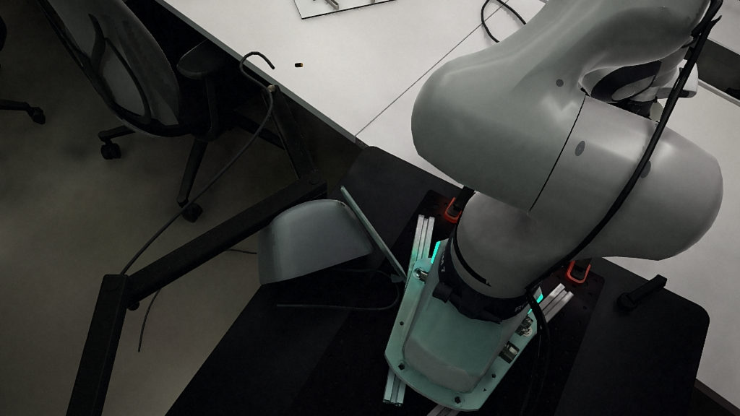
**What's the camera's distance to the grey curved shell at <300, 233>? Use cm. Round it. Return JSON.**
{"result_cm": 70}

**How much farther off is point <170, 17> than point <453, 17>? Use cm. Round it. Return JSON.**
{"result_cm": 38}

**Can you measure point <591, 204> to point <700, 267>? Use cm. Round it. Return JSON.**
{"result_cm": 79}

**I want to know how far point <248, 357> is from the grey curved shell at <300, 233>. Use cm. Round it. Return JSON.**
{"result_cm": 19}

